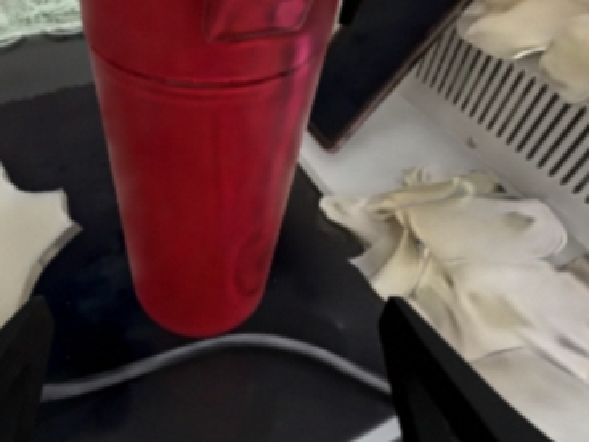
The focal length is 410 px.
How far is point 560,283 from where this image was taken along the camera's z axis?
0.274 metres

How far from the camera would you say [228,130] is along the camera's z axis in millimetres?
94

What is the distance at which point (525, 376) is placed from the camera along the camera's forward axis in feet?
0.831

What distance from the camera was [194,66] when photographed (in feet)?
0.255

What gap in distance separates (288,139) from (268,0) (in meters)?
0.046

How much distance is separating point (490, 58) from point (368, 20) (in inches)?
3.56

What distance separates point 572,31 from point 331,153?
0.530ft

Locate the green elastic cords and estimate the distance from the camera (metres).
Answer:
[37,16], 0.383 metres

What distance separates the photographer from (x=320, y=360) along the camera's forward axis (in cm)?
23.1

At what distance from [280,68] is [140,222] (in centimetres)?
7.1

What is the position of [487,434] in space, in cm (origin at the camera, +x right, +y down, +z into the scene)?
(3.0, 3.4, 8.5)

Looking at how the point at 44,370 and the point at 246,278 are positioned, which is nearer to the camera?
the point at 44,370

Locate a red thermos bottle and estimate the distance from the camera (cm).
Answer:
(191, 108), 8.6 cm

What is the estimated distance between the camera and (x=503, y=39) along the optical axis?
26.1 cm

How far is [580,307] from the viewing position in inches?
10.42

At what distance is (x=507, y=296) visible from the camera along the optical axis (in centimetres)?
25.8

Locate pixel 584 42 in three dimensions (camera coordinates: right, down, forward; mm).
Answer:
(145, -95, 232)
